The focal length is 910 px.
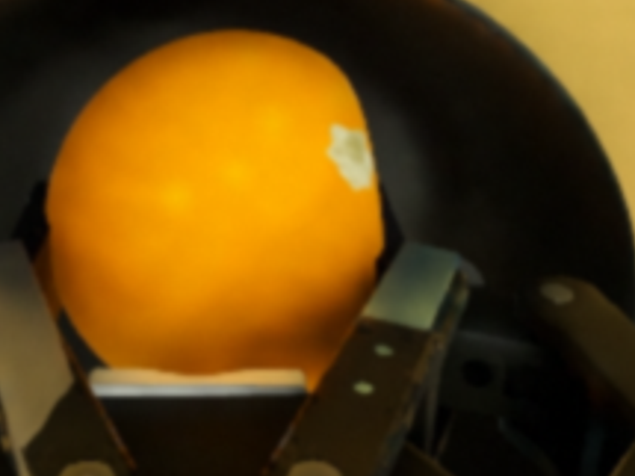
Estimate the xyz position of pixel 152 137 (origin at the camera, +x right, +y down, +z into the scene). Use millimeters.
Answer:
(-29, -17, 154)

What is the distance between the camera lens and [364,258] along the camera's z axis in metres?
0.162

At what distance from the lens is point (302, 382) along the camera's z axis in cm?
13.0

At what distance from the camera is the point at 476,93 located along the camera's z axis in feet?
0.670

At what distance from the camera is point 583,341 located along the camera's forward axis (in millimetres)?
140

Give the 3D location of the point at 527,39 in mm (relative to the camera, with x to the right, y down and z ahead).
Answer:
(52, -51, 231)

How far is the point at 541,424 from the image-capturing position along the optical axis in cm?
15.6

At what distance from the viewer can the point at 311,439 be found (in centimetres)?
11.1

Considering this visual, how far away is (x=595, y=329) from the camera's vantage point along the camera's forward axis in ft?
0.469

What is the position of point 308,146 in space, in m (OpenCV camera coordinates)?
(-0.002, -0.016, 0.156)

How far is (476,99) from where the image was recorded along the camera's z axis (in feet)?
0.676

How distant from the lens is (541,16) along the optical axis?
0.748 feet
